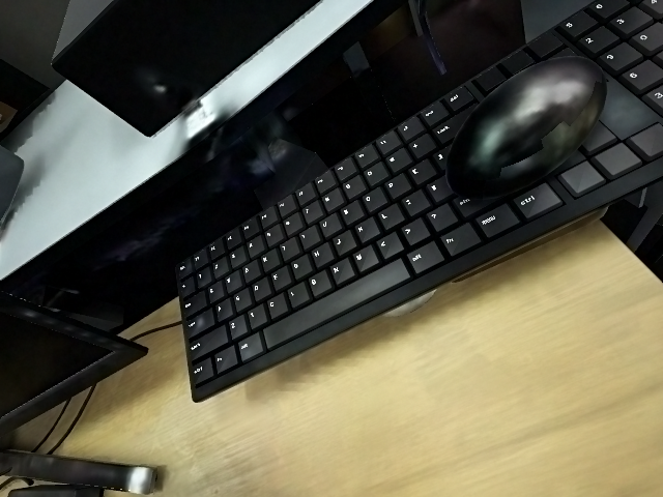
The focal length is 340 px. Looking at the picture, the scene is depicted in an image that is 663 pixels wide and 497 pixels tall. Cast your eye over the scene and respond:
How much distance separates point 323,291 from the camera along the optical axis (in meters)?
0.24

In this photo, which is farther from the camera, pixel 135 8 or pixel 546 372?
pixel 135 8

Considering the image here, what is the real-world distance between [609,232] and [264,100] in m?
0.54

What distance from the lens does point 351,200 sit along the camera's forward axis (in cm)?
25.6

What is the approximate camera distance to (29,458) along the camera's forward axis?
1.320ft

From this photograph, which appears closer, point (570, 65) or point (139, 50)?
point (570, 65)

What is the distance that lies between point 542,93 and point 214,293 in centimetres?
26.4

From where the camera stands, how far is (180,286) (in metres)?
0.31

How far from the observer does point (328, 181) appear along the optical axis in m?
0.27

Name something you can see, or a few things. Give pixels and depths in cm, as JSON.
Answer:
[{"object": "mouse", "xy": [546, 121], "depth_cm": 17.7}, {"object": "black monitor", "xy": [37, 344], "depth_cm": 26.4}]

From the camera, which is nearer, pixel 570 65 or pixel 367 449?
pixel 570 65

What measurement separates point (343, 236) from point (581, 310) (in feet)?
0.55

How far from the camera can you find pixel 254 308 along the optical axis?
0.857 feet

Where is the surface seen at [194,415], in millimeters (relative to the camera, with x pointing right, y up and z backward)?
(-136, -166, -334)

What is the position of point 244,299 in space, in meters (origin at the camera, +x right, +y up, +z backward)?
(-0.069, -0.041, -0.267)

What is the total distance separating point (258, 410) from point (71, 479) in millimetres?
236

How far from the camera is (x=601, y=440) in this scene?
0.639 feet

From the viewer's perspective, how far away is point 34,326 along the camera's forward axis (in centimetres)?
25.0
